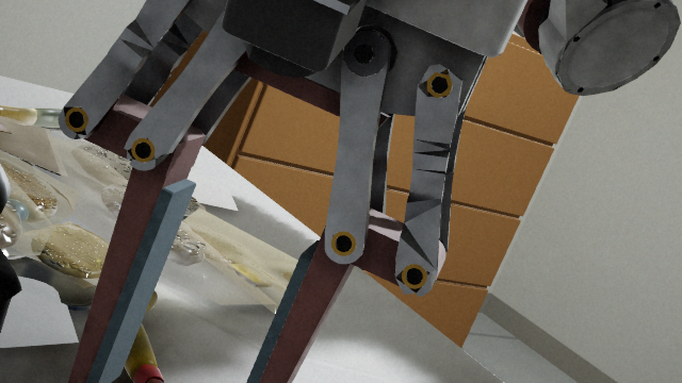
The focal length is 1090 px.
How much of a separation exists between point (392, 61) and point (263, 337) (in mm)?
174

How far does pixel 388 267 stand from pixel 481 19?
0.063 m

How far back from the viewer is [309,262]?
266 mm

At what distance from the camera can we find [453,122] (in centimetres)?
25.0

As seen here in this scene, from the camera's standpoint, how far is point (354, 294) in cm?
50.1

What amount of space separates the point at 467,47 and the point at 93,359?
12.4cm

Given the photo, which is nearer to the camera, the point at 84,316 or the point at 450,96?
the point at 450,96

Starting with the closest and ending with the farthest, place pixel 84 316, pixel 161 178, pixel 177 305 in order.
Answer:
1. pixel 161 178
2. pixel 84 316
3. pixel 177 305

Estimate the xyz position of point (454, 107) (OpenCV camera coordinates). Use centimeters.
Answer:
(2.6, -1.9, 24.9)

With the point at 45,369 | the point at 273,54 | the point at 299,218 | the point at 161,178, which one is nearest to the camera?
the point at 273,54

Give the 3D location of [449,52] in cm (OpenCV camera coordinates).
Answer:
(2.5, -3.2, 25.1)

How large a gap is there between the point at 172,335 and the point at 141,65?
136mm

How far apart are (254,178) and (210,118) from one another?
6.061 ft

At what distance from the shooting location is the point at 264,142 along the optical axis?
2.108 metres

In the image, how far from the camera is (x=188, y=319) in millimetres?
392

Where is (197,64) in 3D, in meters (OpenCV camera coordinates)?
(-0.034, -0.030, 0.258)

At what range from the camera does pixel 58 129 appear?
565 mm

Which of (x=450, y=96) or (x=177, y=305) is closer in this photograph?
(x=450, y=96)

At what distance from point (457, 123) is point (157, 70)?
0.081 m

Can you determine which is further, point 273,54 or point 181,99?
point 181,99

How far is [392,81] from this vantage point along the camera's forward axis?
0.835 ft

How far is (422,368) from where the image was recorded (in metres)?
0.443

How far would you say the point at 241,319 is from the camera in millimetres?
413
